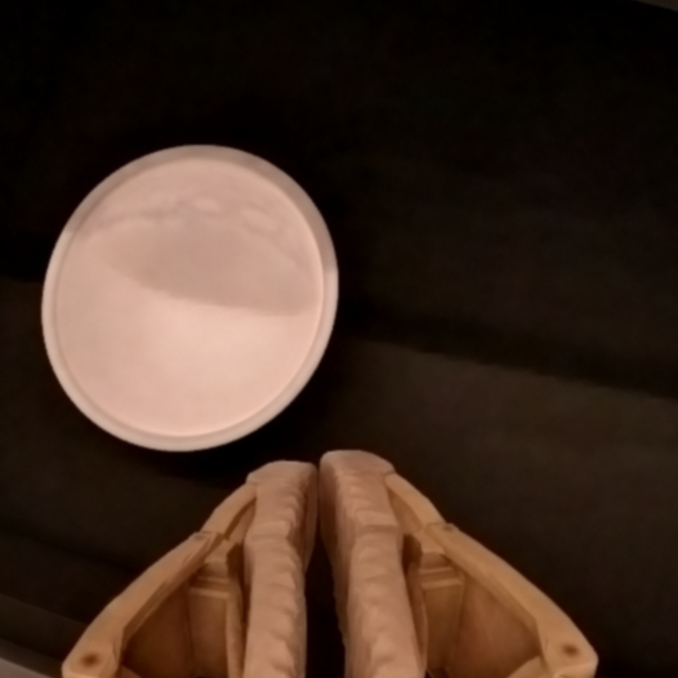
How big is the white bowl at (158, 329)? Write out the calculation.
Actual size: about 12.7 cm
Opposite edges: (120, 438), (260, 157)
Size in pixels = sqrt((260 - 120)^2 + (438 - 157)^2) = 314 px
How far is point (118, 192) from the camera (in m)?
0.29
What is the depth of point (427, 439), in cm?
32.5
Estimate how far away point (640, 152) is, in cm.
32.9
